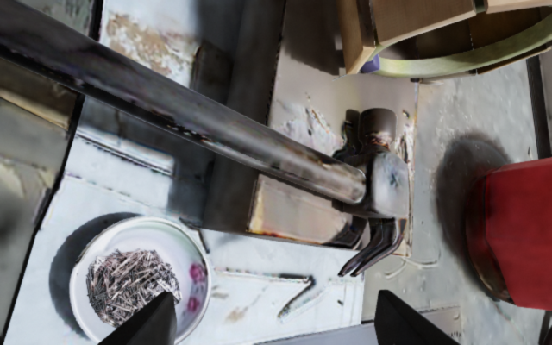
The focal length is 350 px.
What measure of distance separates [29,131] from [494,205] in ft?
1.895

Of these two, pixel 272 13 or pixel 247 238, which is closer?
pixel 272 13

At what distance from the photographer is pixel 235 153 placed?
0.227m

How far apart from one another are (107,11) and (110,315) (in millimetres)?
249

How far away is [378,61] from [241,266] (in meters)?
0.230

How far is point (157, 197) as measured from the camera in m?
0.309

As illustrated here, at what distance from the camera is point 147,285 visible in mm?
290

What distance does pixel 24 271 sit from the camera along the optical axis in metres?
0.260

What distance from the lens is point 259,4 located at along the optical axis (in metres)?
0.339

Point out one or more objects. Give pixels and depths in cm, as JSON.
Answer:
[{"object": "white bowl", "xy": [186, 272], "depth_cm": 30.8}]

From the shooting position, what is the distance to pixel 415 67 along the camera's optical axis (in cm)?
33.8

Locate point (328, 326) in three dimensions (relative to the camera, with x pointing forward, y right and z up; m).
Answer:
(0.392, 0.058, -0.172)

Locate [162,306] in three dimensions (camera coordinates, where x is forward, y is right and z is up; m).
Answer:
(0.094, -0.030, -0.036)

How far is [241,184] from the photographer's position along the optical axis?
0.275 meters

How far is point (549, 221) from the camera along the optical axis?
1.470 ft

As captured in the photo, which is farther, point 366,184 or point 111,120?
point 111,120

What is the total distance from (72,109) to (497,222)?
551 mm

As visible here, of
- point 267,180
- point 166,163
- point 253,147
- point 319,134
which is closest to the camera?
point 253,147
